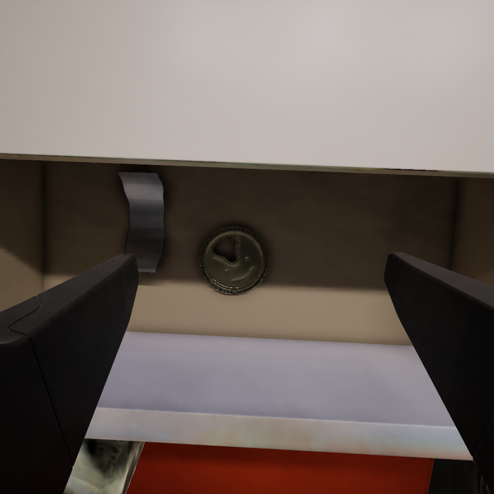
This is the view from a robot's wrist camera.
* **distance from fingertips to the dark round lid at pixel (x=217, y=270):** 163 millimeters
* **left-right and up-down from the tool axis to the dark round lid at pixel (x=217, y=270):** left 24 millimeters / down 81 millimeters
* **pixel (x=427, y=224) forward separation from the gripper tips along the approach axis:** 147 millimeters
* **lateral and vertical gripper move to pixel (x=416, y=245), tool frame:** right 133 millimeters / down 63 millimeters
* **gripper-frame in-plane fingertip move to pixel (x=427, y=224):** right 140 millimeters / down 47 millimeters
